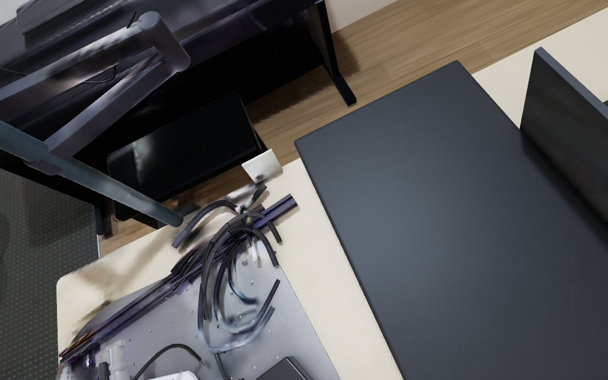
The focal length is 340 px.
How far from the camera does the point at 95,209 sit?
170.6 centimetres

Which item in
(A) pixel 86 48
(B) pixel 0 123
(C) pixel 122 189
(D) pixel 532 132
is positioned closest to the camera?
(B) pixel 0 123

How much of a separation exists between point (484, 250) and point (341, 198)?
7.86 inches

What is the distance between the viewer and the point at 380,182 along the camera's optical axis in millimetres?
506

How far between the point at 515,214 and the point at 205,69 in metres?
1.524

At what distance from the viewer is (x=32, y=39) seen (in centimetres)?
114.2

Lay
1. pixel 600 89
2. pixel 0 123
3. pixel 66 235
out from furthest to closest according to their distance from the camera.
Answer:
pixel 66 235 > pixel 600 89 > pixel 0 123

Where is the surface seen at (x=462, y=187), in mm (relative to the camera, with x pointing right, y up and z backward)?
(218, 4, -473)

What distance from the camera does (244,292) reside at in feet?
1.891

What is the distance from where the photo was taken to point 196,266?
58.5 centimetres

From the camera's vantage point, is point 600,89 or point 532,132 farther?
point 600,89

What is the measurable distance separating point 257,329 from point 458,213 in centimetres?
34.9

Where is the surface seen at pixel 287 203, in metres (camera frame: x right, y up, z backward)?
(-0.029, -0.024, -0.590)

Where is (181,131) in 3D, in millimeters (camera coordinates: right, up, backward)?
(-451, 215, -1261)

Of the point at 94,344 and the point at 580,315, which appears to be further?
the point at 94,344

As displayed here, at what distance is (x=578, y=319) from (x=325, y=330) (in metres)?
0.316

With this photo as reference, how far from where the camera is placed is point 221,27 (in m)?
1.121

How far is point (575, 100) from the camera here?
0.331 metres

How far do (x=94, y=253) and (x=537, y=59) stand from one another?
1893 mm

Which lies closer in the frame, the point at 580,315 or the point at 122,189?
the point at 580,315

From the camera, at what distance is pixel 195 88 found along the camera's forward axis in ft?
5.564

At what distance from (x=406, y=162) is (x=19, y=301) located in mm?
2027

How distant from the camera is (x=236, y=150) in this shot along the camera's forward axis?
116.8 cm
